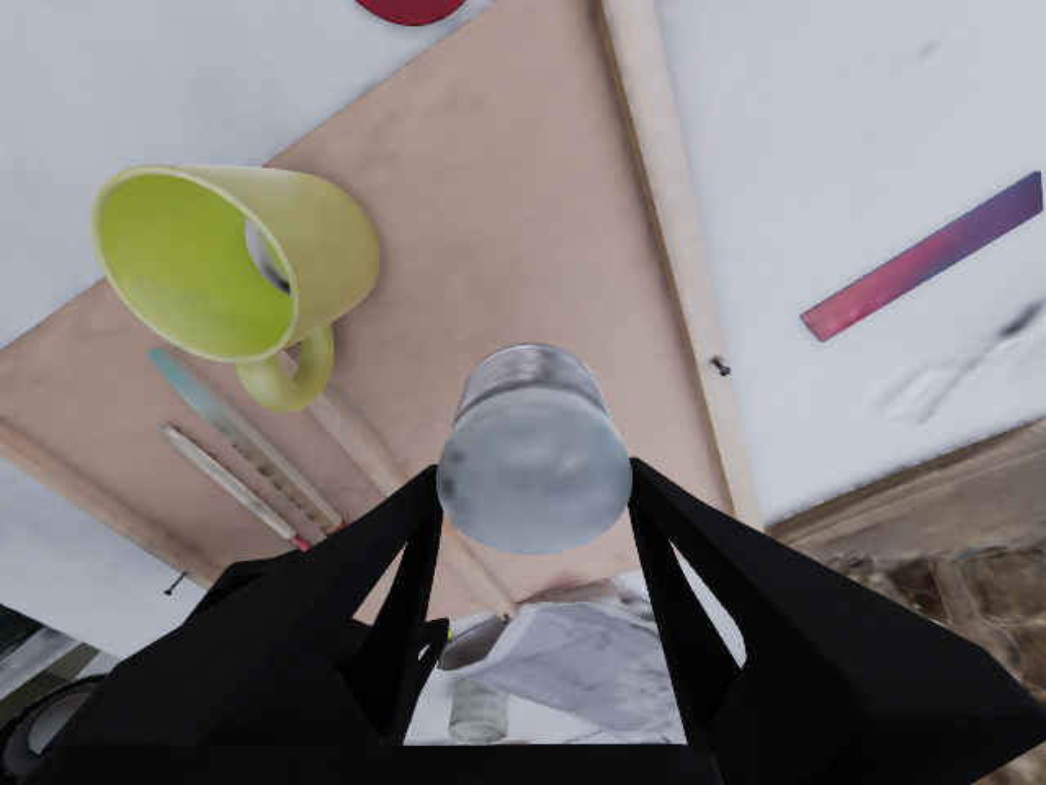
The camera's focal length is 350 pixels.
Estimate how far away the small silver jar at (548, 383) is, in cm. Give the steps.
Physical span ~ 5.0 cm
Opposite edges: (464, 385), (598, 382)
Apparent span = sqrt((598 - 464)**2 + (385 - 382)**2) = 134 px
Depth = focal length * physical span / apparent span = 350 * 5.0 / 134 = 13.1 cm
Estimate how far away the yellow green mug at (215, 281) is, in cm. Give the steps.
Physical span ~ 9.7 cm
Opposite edges: (173, 344), (291, 171)
Apparent span = sqrt((291 - 173)**2 + (344 - 171)**2) = 209 px
Depth = focal length * physical span / apparent span = 350 * 9.7 / 209 = 16.2 cm
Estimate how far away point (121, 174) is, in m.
0.125
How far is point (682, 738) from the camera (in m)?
0.583
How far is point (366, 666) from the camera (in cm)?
8.3
